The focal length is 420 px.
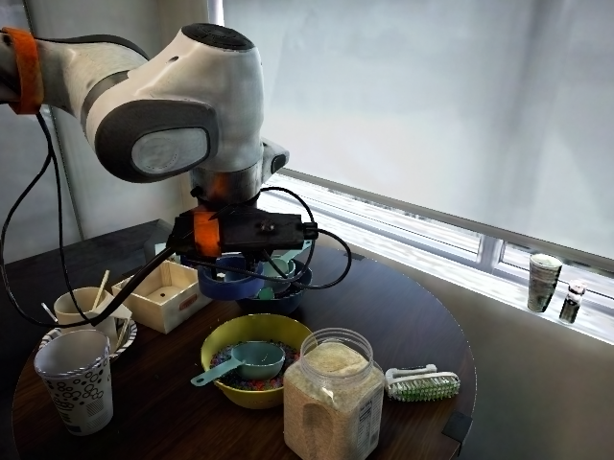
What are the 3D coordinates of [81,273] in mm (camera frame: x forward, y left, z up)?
(1676, 894, -173)

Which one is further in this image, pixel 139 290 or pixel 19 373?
pixel 19 373

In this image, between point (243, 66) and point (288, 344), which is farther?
point (288, 344)

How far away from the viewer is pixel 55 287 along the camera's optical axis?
1618 millimetres

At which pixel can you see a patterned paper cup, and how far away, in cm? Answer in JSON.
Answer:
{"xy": [90, 412], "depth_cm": 56.0}

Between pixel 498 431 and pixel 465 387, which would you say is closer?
pixel 465 387

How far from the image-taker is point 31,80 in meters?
0.388

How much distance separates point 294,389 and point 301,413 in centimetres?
3.2

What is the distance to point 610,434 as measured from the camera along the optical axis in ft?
3.677

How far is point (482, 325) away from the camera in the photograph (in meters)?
1.287

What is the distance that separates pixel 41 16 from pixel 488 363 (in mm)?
2043

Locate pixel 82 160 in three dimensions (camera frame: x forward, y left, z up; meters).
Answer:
(1.900, 1.009, 0.312)

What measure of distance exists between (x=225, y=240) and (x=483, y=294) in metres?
1.022

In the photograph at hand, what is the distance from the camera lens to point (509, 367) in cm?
126.5

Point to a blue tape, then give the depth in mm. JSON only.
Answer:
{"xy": [224, 294], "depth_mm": 593}

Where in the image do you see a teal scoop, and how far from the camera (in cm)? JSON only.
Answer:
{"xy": [269, 362], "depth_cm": 67.6}

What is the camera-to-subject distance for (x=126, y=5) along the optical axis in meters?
1.848

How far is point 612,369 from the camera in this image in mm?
1068

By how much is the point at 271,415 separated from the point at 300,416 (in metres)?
0.114

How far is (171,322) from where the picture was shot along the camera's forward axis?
78.2 centimetres

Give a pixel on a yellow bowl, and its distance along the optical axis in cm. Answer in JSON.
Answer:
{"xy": [271, 330], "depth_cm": 71.8}

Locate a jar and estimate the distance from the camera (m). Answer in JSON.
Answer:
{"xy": [342, 374], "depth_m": 0.521}
